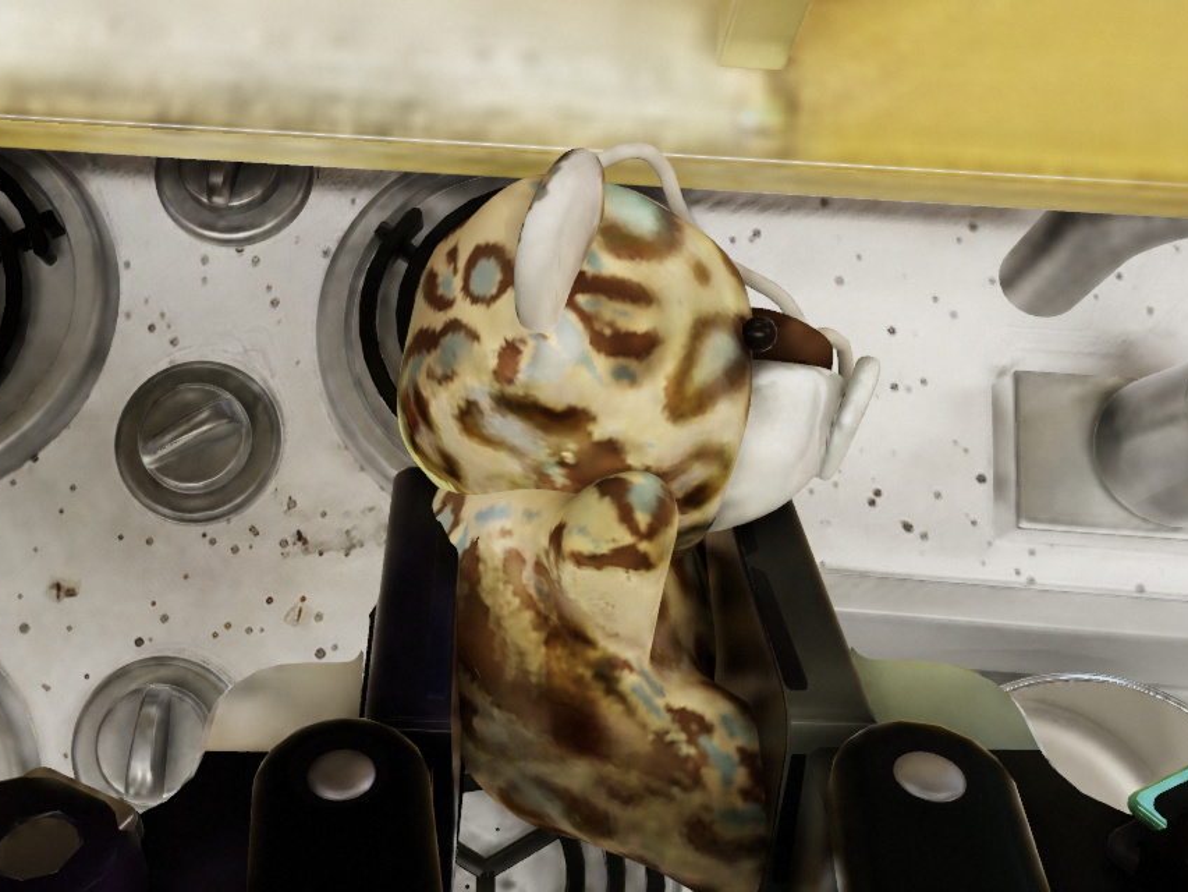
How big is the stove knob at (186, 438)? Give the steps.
Actual size ~ 3.6 cm
Edges: (137, 438), (251, 438)
Apparent size = 251 - 137 = 114 px
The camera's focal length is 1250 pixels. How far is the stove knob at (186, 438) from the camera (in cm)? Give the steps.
Distance from the camera = focal length * actual size / apparent size = 1250 * 3.6 / 114 = 39.5 cm
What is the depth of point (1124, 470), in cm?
36.7
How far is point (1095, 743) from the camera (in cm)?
44.2
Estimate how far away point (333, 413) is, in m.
0.40
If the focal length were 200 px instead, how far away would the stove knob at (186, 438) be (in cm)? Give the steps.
Distance from the camera = focal length * actual size / apparent size = 200 * 3.6 / 114 = 6.3 cm
